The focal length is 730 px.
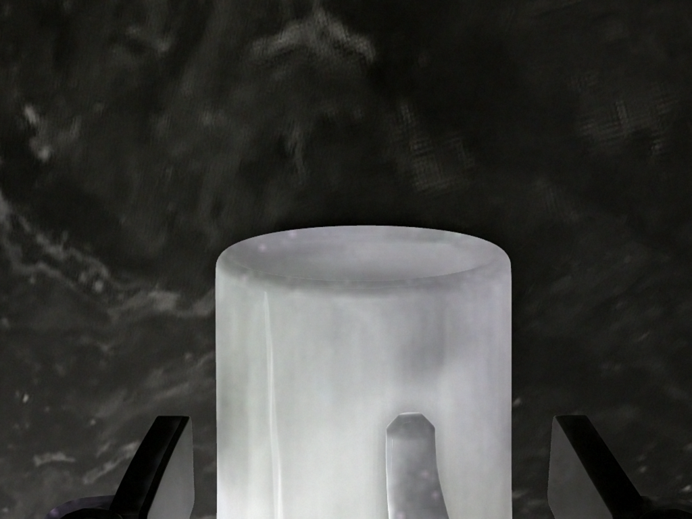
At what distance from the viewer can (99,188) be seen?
0.191m

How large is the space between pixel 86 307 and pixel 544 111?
132 mm

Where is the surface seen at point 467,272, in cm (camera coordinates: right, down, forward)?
(2.3, 0.2, 13.9)

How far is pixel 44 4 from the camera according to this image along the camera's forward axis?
0.587ft

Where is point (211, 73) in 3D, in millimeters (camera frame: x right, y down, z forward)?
(-33, -46, 183)

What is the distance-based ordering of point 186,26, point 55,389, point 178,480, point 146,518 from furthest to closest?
point 55,389 → point 186,26 → point 178,480 → point 146,518

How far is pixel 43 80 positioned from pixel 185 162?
4.0cm

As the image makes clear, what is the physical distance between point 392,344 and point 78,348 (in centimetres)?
10.9

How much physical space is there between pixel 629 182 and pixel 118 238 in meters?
0.134

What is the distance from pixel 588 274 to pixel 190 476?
114mm

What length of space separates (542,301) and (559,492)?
0.061m

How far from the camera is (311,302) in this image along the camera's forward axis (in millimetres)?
133

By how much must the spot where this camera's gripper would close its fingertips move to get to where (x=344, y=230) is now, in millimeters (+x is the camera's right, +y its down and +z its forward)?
(-6, -47, 21)

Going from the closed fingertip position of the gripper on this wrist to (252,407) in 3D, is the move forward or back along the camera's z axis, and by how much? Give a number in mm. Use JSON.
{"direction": "back", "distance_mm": 24}

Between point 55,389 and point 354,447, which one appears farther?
point 55,389

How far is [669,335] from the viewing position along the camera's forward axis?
20.0 centimetres

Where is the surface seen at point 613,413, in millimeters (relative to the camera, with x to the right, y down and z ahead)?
(75, 43, 207)

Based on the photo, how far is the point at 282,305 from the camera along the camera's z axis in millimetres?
135

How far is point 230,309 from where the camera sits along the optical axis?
14.6cm

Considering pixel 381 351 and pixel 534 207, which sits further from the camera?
pixel 534 207

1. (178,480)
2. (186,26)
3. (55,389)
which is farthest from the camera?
(55,389)

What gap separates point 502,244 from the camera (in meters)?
0.194

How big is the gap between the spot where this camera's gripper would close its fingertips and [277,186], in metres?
0.067

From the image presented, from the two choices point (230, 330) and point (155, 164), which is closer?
point (230, 330)

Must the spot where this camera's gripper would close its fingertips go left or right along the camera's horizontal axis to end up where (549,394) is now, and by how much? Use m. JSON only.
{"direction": "right", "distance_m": 0.051}

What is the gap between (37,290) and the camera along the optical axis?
19.9 centimetres

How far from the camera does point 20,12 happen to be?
179 millimetres
